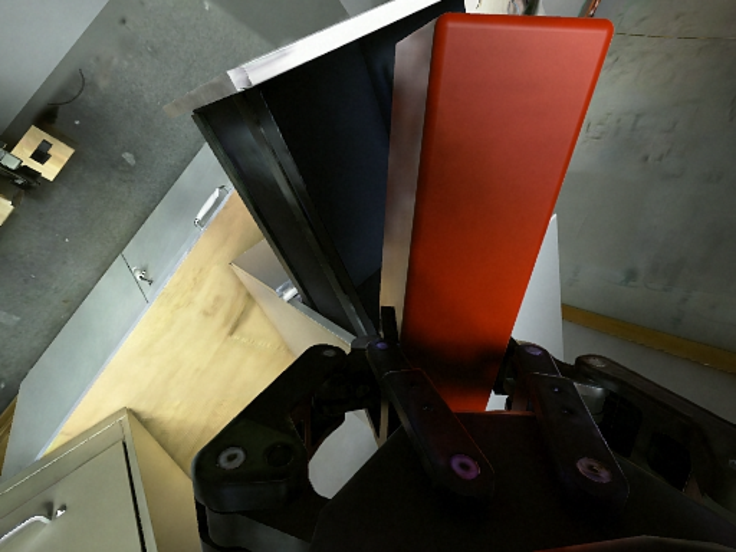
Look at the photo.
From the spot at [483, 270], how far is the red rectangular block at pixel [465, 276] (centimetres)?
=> 0.6
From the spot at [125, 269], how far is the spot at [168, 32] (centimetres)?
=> 99.9
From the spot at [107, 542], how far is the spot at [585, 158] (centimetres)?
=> 180.4
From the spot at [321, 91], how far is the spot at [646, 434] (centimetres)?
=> 63.2
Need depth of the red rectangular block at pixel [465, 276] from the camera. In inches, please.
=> 4.4
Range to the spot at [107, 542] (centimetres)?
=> 56.4
